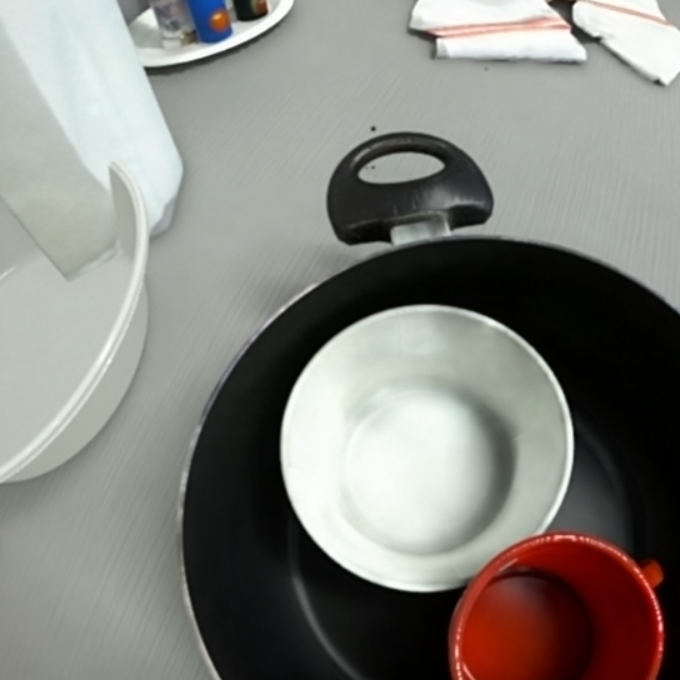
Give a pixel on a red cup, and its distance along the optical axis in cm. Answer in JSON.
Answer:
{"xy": [586, 674], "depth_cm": 20.1}

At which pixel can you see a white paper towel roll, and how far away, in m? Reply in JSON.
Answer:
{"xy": [19, 46], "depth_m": 0.226}

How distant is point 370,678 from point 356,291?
198 mm

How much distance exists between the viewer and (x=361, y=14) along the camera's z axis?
53.0 cm

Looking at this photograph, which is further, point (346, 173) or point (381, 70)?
point (381, 70)

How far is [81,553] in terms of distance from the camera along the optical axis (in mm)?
278

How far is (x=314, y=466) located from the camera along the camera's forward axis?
0.24 m

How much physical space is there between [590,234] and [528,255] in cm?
15.9

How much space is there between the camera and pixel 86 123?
288 millimetres

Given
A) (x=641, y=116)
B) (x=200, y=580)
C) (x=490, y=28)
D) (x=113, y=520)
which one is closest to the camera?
(x=200, y=580)

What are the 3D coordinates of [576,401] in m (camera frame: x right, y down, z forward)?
(0.141, 0.036, 0.283)

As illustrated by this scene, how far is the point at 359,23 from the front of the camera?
20.42 inches

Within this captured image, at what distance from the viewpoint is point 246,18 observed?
539 millimetres

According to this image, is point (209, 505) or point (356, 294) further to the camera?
point (356, 294)

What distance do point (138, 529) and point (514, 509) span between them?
21.7cm

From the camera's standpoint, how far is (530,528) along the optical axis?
200 mm

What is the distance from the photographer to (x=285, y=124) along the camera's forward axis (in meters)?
0.43

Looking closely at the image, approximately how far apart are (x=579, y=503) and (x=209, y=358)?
0.802 ft

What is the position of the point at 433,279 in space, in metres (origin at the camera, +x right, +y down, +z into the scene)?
(0.046, -0.030, 0.250)
